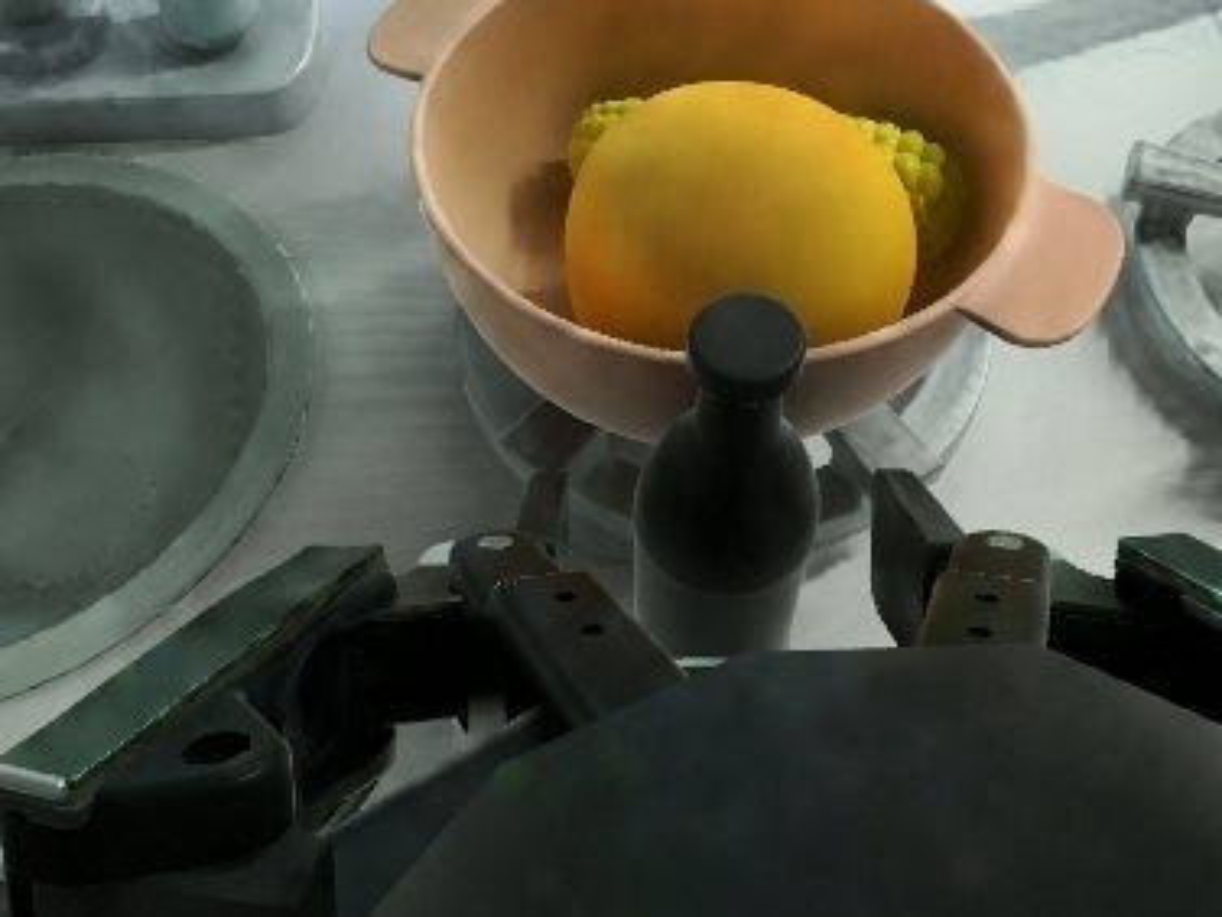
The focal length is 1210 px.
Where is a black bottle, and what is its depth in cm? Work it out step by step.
Location: (729, 531)
Edges: (641, 476), (815, 476)
Size in the image = 815 - 641 = 174 px
True size: about 2.8 cm
Distance from the camera = focal length * true size / size in the image = 1210 * 2.8 / 174 = 19.5 cm
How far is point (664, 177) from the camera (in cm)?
20.8
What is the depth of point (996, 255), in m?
0.212
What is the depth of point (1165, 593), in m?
0.141
